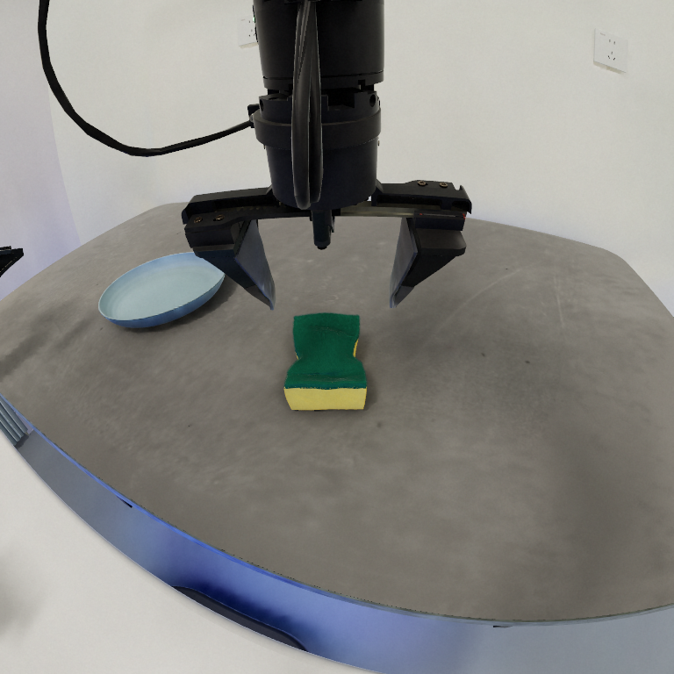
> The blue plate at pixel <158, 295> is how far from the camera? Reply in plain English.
Maybe 436 mm.
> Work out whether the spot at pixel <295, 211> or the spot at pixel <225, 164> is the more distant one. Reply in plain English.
I'd go with the spot at pixel <225, 164>.
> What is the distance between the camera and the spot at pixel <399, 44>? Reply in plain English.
I'd estimate 520 mm.
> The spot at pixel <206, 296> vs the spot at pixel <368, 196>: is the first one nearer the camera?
No.
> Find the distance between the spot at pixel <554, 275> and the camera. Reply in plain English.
It's roughly 487 mm from the lens.
